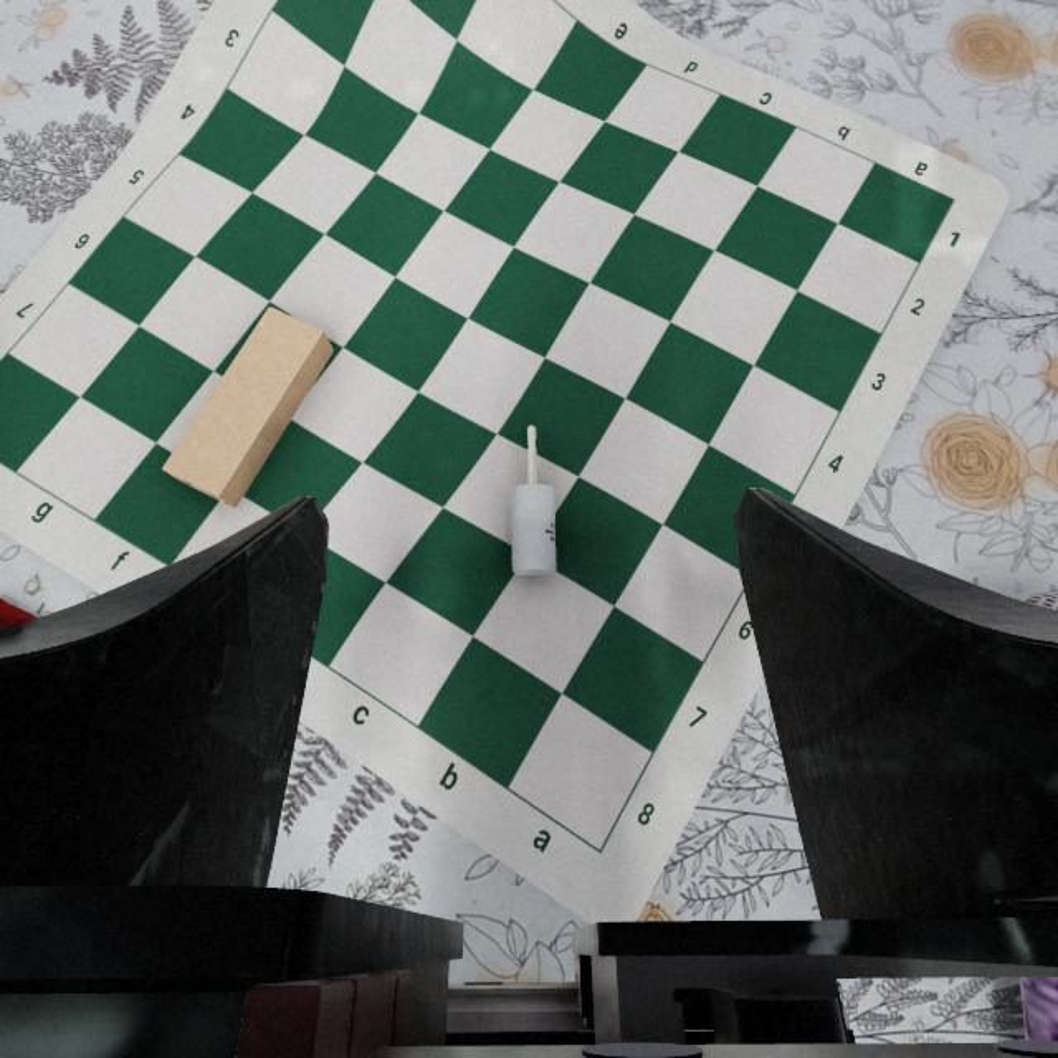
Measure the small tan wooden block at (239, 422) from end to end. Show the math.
Physical span ≈ 7.5 cm
Endpoints: (198, 489), (302, 322)
Span in the image = √((302 − 198)² + (489 − 322)²) = 197 px
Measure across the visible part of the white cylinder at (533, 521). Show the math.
Physical span ≈ 5.6 cm
Endpoints: (533, 426), (533, 574)
Span in the image = 574 − 426 = 148 px
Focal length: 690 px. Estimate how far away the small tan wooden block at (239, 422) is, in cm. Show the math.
Depth = focal length × physical span / span in the image = 690 × 7.5 / 197 = 26.3 cm
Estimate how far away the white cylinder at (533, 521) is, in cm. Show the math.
Depth = focal length × physical span / span in the image = 690 × 5.6 / 148 = 26.1 cm
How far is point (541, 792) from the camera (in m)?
0.23
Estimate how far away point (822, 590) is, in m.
0.11
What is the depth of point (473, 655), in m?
0.25
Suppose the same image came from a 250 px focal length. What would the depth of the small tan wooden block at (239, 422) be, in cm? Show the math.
Depth = focal length × physical span / span in the image = 250 × 7.5 / 197 = 9.5 cm
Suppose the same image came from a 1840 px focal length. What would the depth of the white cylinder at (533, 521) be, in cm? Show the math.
Depth = focal length × physical span / span in the image = 1840 × 5.6 / 148 = 69.6 cm
